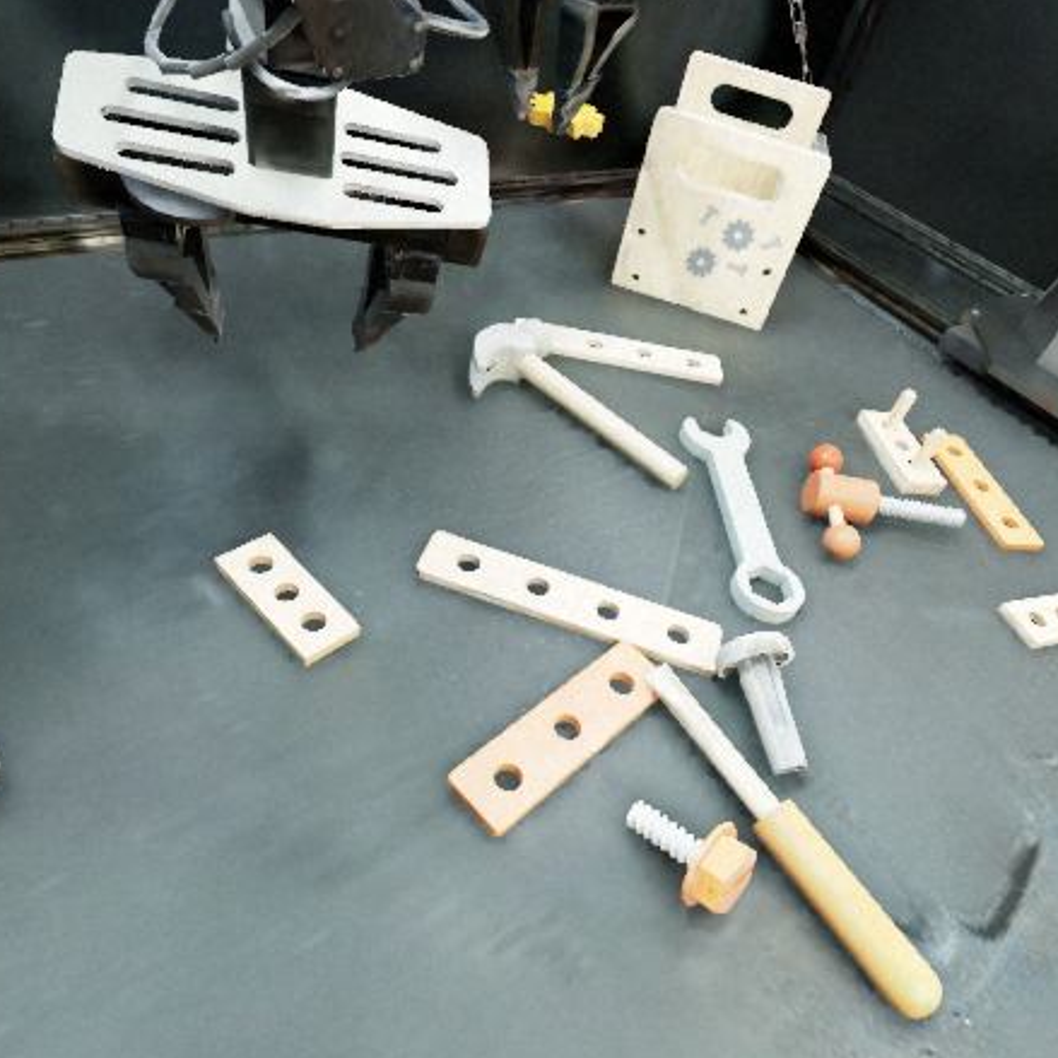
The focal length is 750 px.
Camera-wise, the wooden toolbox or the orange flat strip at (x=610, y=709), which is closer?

The orange flat strip, by the look of it.

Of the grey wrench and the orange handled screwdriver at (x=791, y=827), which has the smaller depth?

Closer: the orange handled screwdriver

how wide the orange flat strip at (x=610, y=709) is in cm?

Somewhere near 3.1 centimeters.

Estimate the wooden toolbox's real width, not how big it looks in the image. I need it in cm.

It's about 12.6 centimeters across.

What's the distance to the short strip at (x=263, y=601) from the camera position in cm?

About 33.0 centimeters.

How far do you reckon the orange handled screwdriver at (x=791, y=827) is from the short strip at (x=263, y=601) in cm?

Roughly 23.9 centimeters.

